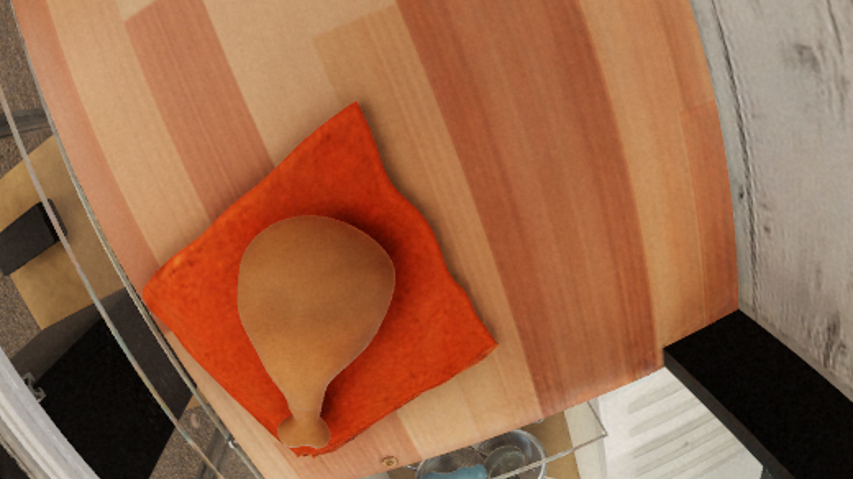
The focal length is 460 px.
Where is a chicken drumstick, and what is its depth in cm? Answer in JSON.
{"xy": [307, 286], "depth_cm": 12.5}
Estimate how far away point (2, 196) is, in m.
0.490
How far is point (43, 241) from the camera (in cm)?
48.2
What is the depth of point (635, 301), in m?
0.176
